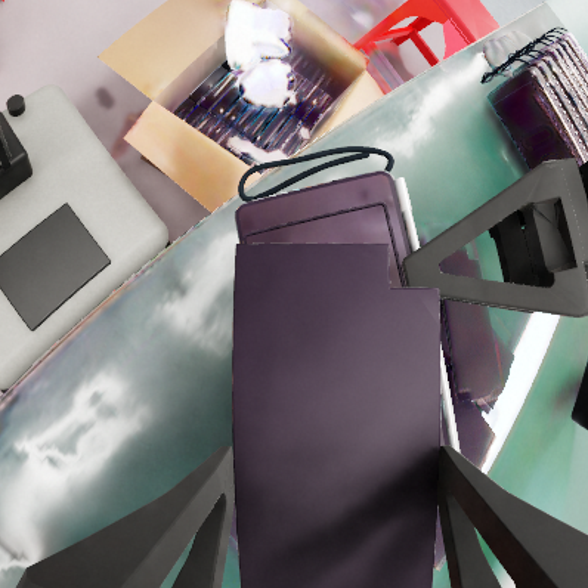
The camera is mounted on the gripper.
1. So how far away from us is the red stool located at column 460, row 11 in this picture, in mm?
963 mm
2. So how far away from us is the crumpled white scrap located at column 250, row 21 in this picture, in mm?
842 mm
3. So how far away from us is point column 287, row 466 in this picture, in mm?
118 mm
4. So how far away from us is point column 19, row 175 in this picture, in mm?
625 mm
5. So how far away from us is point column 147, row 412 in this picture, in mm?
234 mm
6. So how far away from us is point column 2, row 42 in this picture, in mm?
813 mm
